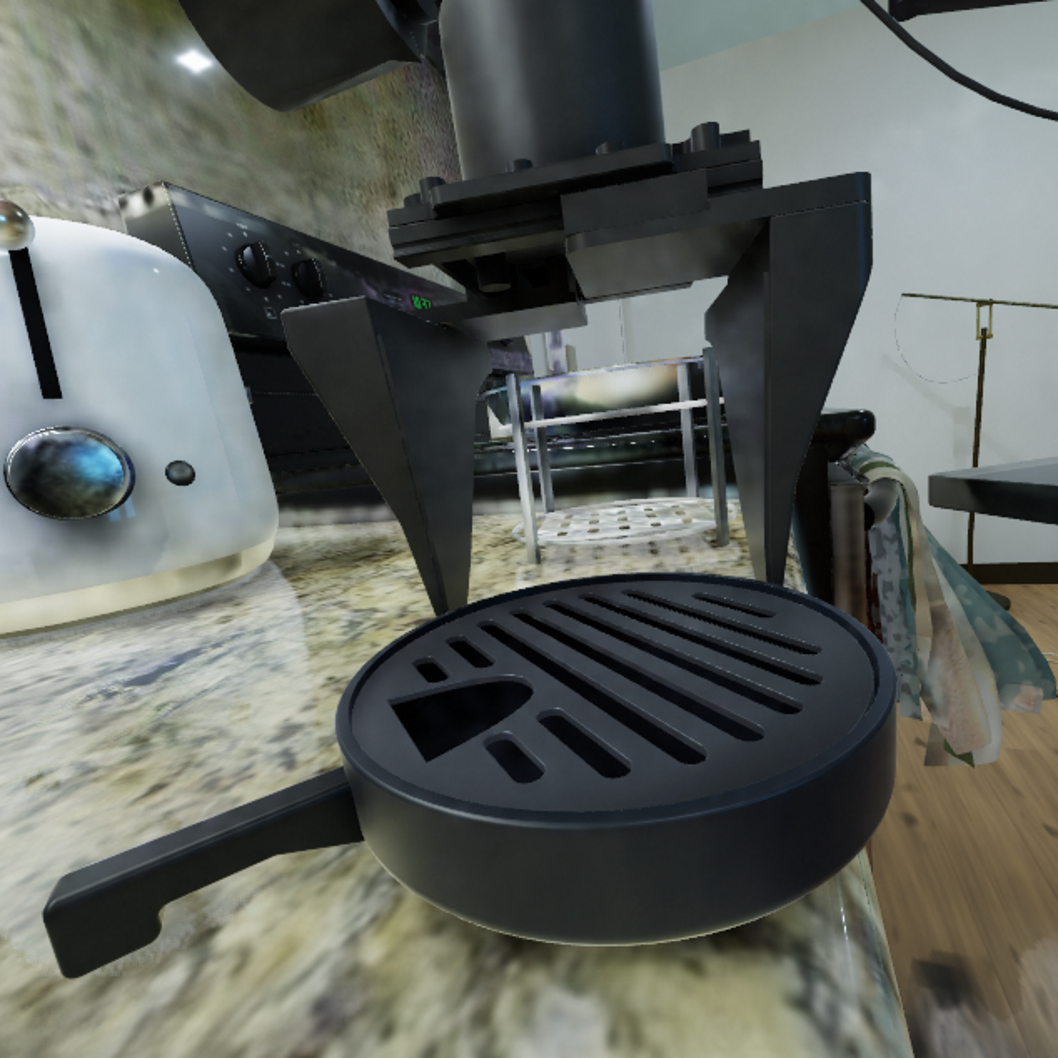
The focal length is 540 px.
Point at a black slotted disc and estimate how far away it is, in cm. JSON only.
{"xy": [838, 648], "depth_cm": 8.8}
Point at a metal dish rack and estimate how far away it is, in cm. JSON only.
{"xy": [573, 536], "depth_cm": 28.2}
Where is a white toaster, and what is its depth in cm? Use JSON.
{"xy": [124, 423], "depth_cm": 25.9}
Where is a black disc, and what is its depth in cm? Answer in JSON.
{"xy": [680, 845], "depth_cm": 5.4}
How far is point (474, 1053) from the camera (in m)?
0.060
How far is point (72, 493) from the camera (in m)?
0.235
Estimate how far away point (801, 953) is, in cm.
6.7
